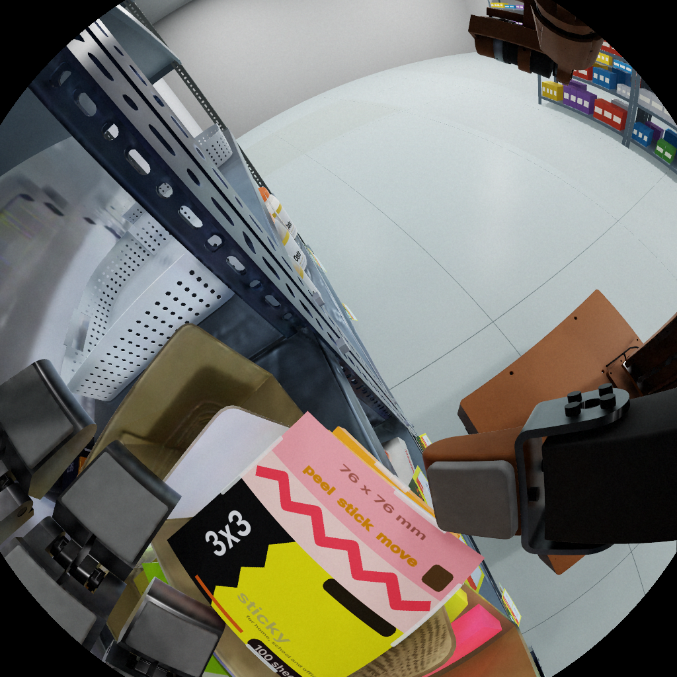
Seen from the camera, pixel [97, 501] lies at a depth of 2 inches.
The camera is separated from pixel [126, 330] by 8 inches.
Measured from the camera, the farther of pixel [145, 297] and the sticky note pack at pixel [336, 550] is pixel [145, 297].
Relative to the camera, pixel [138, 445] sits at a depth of 6 inches.
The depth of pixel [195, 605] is 2 inches.
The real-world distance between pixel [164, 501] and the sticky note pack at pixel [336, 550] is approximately 2 inches.
